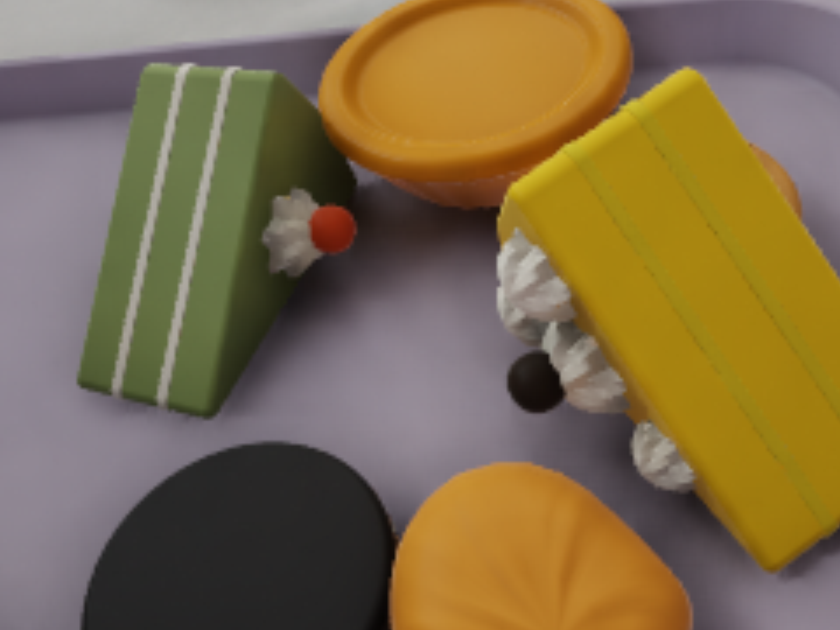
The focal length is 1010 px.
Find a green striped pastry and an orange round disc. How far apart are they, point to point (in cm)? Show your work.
Green striped pastry: pixel (246, 183), depth ≈ 18.2 cm
Orange round disc: pixel (530, 68), depth ≈ 19.8 cm
Gap in the image plane ≈ 5.8 cm
Depth gap = 19.8 - 18.2 = 1.6 cm
Total distance = √(gap in the image plane² + depth gap²) = √(5.8² + 1.6²) = 6.0 cm
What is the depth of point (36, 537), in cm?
17.1
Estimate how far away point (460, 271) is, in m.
0.193
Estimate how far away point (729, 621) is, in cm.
13.6
